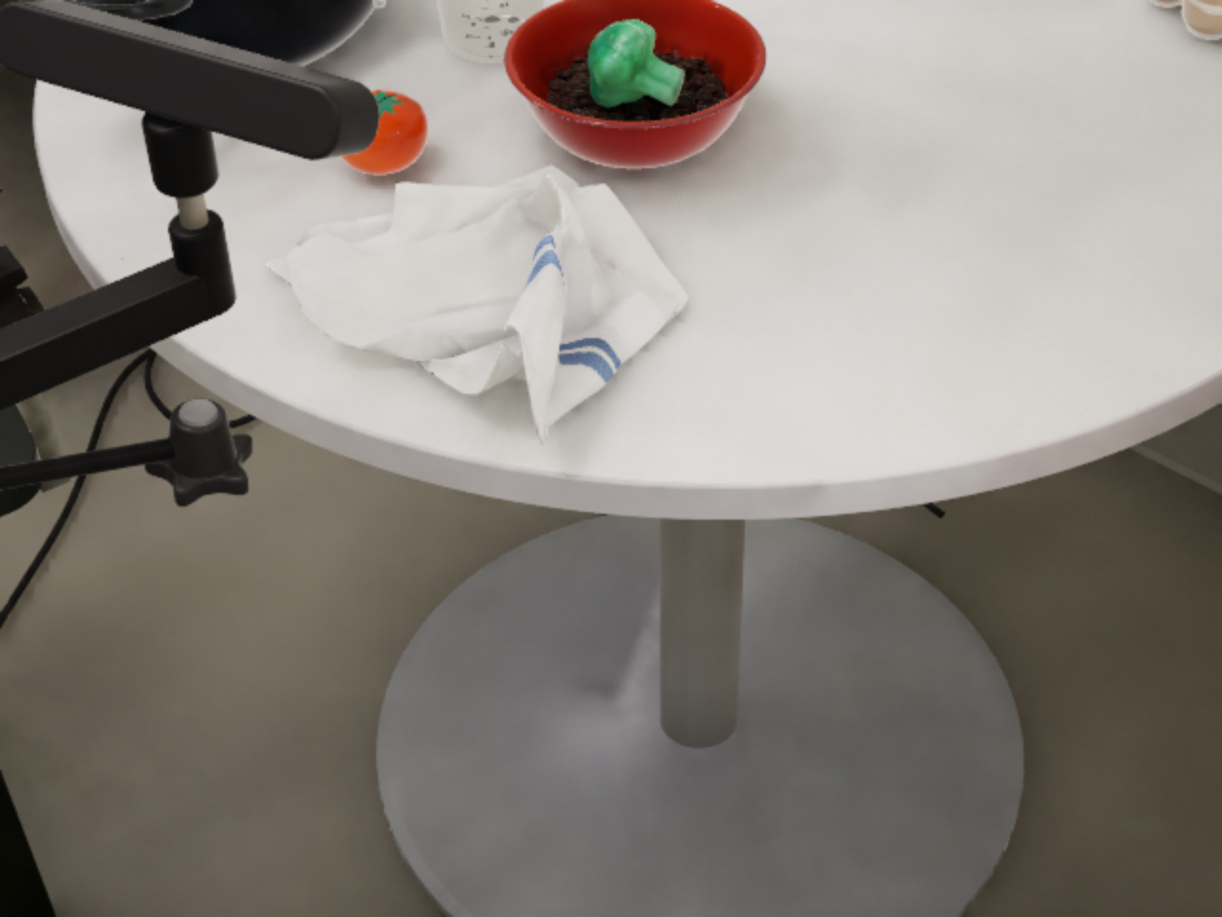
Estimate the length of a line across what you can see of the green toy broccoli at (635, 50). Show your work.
True span ≈ 5.0 cm
Edges: (635, 19), (637, 101)
Span in the image = √((637 − 635)² + (101 − 19)²) = 82 px
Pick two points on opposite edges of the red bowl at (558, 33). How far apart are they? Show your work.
True span ≈ 14.7 cm
Edges: (514, 84), (755, 84)
Span in the image = 755 − 514 = 241 px
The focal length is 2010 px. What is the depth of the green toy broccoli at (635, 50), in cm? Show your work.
Distance = focal length × true span ÷ span in the image = 2010 × 5.0 ÷ 82 = 122.6 cm
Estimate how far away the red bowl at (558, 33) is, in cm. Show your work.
Distance = focal length × true span ÷ span in the image = 2010 × 14.7 ÷ 241 = 122.6 cm
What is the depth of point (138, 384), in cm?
228.1
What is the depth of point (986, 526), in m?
2.094
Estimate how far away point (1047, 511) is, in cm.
210.9
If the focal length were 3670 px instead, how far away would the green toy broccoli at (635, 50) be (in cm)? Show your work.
Distance = focal length × true span ÷ span in the image = 3670 × 5.0 ÷ 82 = 223.8 cm
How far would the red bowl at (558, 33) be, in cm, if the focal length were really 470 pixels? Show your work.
Distance = focal length × true span ÷ span in the image = 470 × 14.7 ÷ 241 = 28.7 cm
